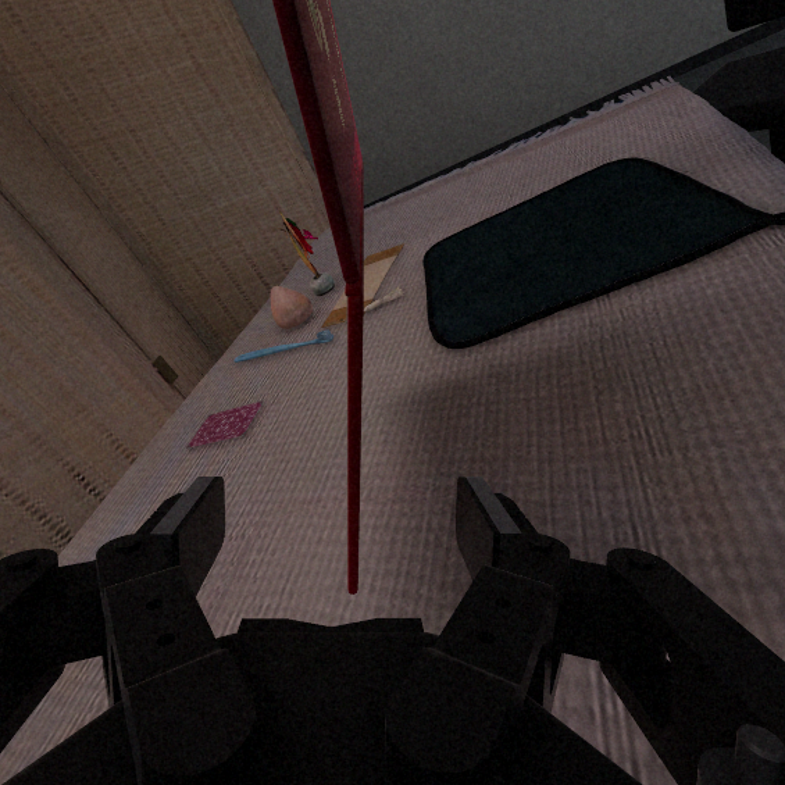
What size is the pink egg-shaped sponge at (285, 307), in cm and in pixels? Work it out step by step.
Real span ≈ 6.2 cm
Edge pixels: (271, 307), (312, 307)
Apparent span = 312 - 271 = 41 px
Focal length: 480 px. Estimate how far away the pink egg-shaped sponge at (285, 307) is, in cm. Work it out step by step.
Distance from the camera = focal length * real span / apparent span = 480 * 6.2 / 41 = 72.6 cm
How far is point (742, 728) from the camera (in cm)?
6.0
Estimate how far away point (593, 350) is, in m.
0.370
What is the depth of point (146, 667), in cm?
6.3
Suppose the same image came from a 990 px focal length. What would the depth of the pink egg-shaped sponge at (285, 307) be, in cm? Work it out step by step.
Distance from the camera = focal length * real span / apparent span = 990 * 6.2 / 41 = 149.7 cm
